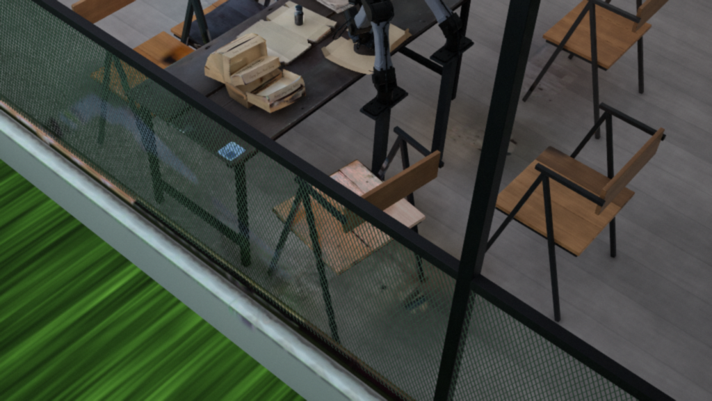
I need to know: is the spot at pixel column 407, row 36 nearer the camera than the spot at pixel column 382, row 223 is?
No
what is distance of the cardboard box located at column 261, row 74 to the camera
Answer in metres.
3.72
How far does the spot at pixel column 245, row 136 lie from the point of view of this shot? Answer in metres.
3.14
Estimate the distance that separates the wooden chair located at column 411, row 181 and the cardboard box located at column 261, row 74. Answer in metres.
0.76
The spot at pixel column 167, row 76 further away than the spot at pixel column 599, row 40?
No
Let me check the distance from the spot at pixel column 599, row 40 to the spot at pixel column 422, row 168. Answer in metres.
1.60
